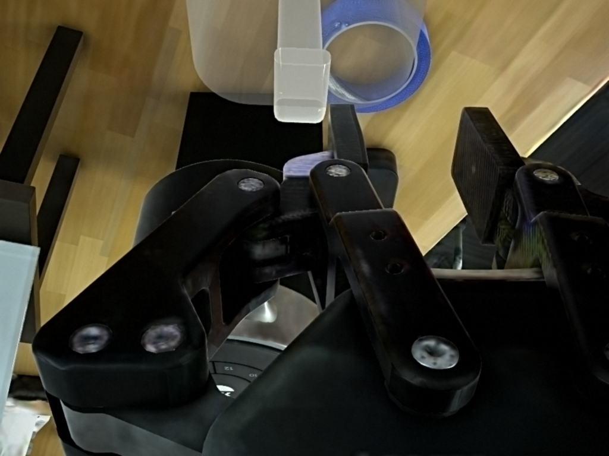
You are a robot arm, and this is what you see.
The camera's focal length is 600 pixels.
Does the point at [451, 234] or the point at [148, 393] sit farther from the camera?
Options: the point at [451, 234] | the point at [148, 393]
the point at [451, 234]
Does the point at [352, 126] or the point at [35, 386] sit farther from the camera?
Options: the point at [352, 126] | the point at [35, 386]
the point at [35, 386]
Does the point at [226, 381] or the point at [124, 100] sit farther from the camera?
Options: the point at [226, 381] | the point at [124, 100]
the point at [124, 100]
